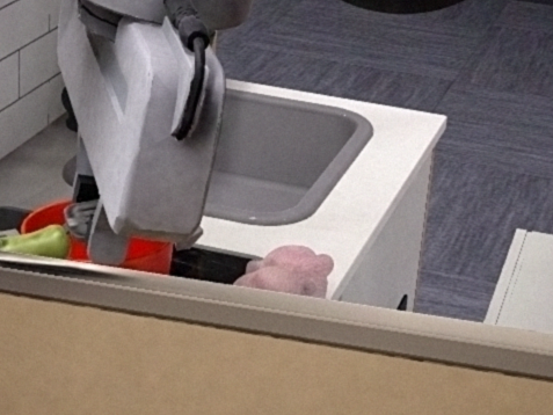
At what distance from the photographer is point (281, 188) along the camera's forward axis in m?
1.173

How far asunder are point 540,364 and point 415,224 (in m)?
0.657

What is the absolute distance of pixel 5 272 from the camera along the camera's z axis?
1.820 feet

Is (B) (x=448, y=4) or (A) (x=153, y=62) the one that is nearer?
(B) (x=448, y=4)

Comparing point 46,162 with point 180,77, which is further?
point 46,162

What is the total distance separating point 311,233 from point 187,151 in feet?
1.217

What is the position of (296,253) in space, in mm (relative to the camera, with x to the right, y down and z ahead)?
(11, 26, 843)

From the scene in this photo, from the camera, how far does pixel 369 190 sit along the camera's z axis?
3.352 feet

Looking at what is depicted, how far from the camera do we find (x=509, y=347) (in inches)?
19.73

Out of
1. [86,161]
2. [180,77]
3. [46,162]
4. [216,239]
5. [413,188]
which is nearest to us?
[180,77]

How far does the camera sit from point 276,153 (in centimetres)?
117.2

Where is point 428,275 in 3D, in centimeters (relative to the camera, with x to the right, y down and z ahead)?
(24.6, 11.0, 239.3)

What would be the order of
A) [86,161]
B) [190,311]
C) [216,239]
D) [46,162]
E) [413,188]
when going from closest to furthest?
1. [190,311]
2. [86,161]
3. [216,239]
4. [46,162]
5. [413,188]

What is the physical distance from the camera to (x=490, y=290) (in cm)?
235.8

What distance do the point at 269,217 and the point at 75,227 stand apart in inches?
11.03

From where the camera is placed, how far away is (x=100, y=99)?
2.114ft

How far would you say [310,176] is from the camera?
116.7 cm

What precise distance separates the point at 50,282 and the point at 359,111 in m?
0.647

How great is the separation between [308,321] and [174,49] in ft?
0.443

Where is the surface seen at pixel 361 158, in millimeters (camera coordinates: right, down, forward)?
(62, -36, 1078)

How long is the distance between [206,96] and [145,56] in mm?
29

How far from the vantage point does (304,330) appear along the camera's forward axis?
524mm

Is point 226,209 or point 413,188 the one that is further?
point 413,188
